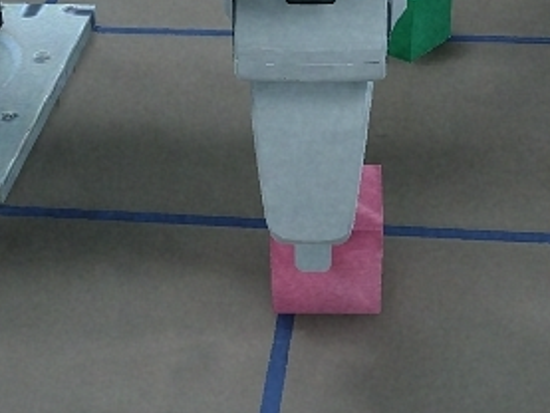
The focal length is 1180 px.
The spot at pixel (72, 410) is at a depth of sixty centimetres.
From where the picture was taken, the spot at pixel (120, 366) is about sixty-three centimetres away.
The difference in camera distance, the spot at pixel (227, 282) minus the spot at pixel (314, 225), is sixteen centimetres.
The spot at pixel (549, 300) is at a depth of sixty-six centimetres.
